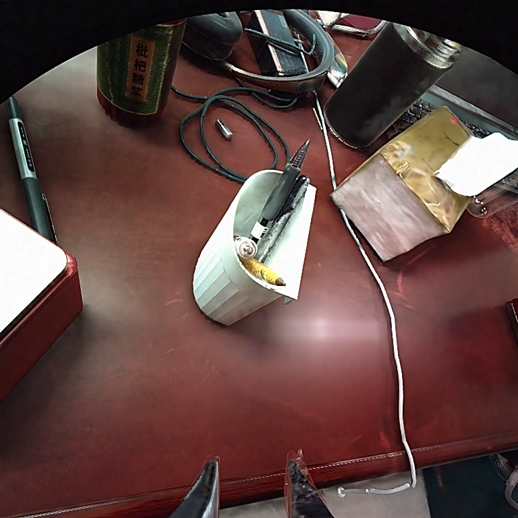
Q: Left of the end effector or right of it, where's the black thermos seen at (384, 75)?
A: right
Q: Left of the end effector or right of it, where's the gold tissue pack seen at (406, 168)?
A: right
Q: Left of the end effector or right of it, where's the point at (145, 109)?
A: left
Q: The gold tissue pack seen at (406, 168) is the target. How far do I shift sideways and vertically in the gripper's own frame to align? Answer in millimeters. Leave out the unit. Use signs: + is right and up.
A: [139, 108]
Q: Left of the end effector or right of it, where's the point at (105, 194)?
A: left
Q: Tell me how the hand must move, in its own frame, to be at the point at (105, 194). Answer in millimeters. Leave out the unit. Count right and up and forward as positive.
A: [-123, 84, 190]
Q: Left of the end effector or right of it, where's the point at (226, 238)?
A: left
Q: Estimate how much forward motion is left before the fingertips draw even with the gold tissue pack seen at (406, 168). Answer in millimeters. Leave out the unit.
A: 233
